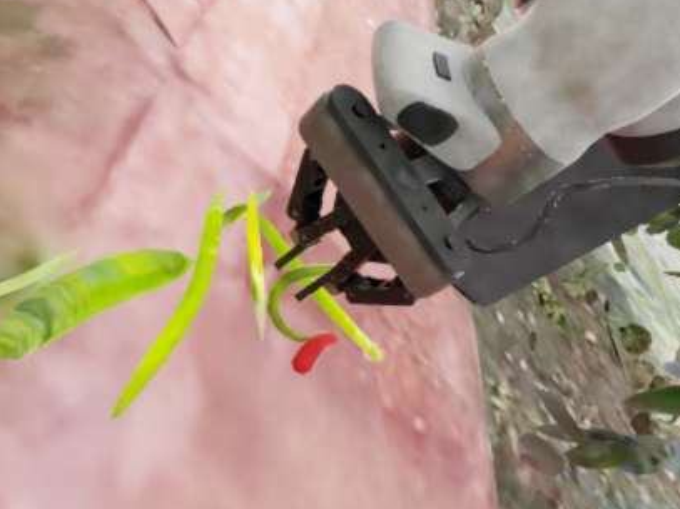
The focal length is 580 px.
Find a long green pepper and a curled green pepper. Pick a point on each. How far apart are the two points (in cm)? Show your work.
Long green pepper: at (81, 299), depth ≈ 31.1 cm
Curled green pepper: at (296, 272), depth ≈ 47.8 cm
Offset in the image plane ≈ 8.0 cm
Depth offset = 47.8 − 31.1 = 16.7 cm
Distance = √(offset in the image plane² + depth offset²) = √(8.0² + 16.7²) = 18.5 cm
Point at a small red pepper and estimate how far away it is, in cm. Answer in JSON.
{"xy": [308, 354], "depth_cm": 44.6}
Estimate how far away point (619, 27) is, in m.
0.274
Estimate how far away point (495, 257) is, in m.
0.692
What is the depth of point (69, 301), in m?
0.305
